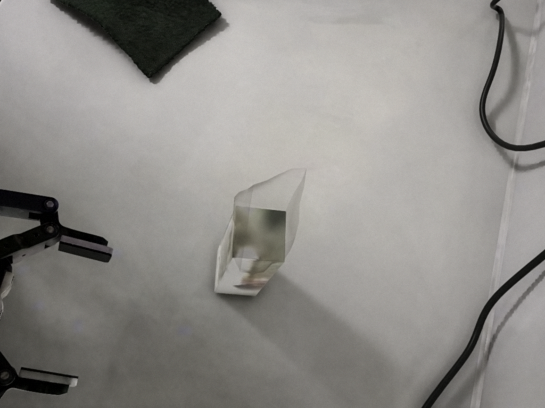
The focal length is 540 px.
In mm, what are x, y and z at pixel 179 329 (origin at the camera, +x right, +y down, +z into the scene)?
(-81, 109, 472)

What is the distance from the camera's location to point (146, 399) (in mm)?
447

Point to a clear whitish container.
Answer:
(239, 261)

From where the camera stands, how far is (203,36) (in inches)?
23.22

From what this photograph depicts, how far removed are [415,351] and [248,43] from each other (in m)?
0.366

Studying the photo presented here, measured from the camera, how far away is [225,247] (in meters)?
0.430

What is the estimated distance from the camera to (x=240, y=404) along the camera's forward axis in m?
0.460

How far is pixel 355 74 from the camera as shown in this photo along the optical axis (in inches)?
24.16

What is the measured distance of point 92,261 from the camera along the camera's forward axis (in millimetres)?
478

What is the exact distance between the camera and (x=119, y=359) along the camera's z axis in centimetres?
45.4

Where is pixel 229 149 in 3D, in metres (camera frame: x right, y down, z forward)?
(-0.043, -0.055, 0.546)

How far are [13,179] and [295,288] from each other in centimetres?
27.5

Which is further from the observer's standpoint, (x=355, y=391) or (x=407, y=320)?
(x=407, y=320)

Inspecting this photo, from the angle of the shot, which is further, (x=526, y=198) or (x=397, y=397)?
(x=526, y=198)

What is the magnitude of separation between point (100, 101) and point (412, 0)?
40.1cm

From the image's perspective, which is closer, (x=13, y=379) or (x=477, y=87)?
(x=13, y=379)

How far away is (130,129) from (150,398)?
25.2 centimetres

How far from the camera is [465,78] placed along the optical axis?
645 millimetres
